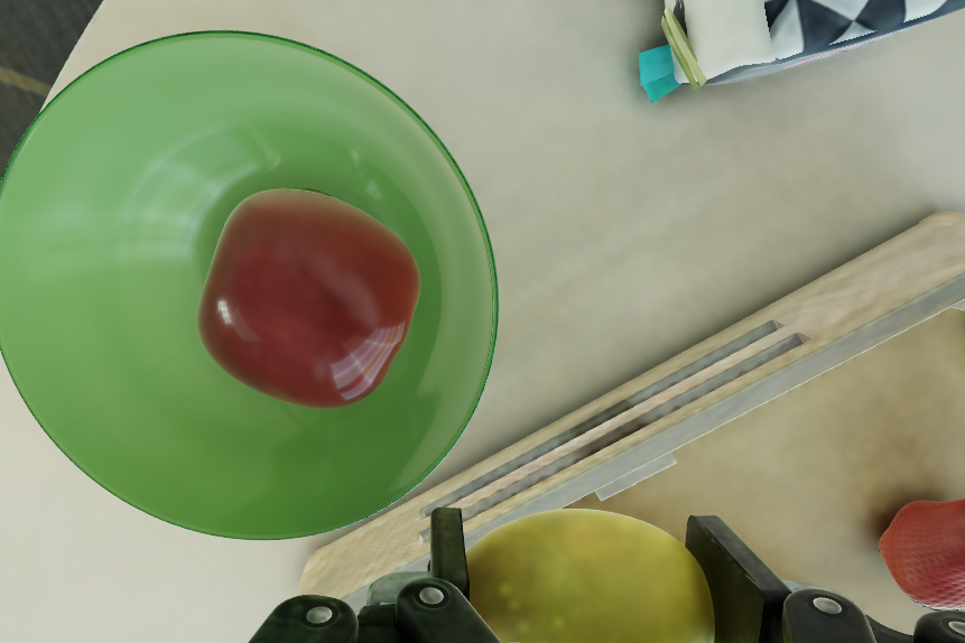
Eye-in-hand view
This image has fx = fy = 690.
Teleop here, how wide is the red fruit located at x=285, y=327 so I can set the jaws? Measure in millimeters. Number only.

69

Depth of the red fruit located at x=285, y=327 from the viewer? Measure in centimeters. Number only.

22.2

